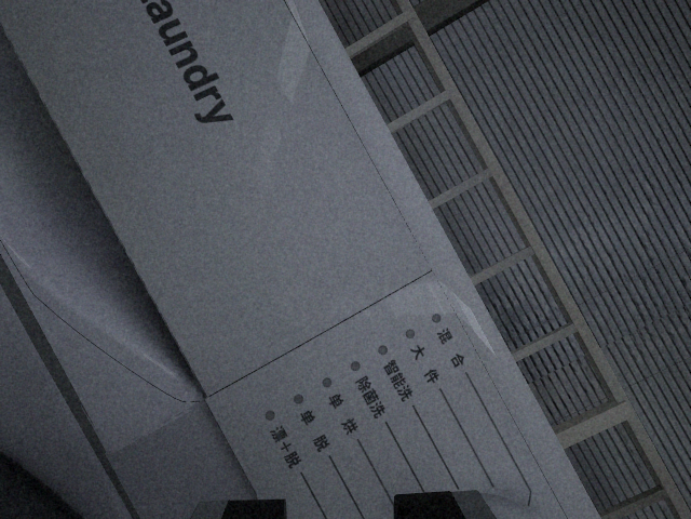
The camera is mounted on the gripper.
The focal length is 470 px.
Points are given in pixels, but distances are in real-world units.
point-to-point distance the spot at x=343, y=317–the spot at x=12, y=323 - 10.8 cm.
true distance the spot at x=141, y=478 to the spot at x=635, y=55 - 147.1 cm.
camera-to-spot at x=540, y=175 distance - 125.1 cm.
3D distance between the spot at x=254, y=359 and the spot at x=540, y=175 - 125.8 cm.
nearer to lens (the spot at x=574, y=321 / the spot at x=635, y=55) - The spot at x=574, y=321.
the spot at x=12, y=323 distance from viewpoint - 15.2 cm.
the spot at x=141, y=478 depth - 15.1 cm.
